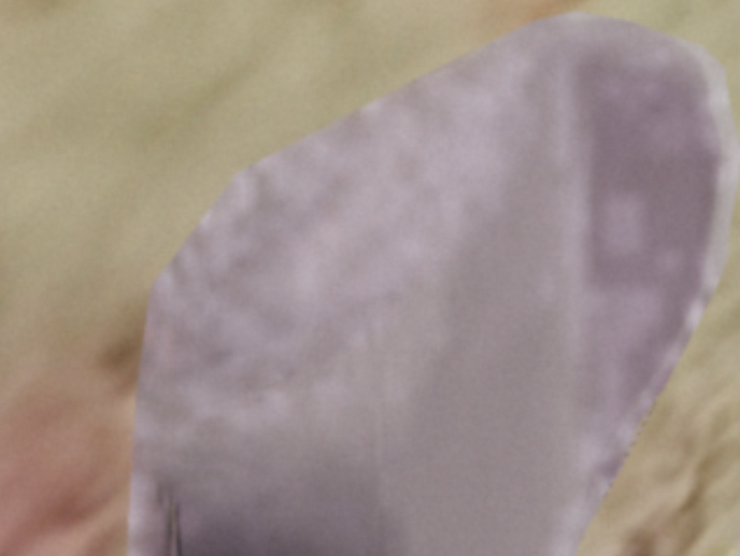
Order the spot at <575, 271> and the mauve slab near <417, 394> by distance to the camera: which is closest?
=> The mauve slab near <417, 394>
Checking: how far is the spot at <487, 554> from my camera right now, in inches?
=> 4.9 in
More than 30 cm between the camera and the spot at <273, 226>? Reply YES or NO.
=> NO
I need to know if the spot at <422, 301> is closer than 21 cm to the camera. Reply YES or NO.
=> YES
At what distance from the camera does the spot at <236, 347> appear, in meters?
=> 0.113 m
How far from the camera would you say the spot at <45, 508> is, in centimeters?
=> 25.1 cm
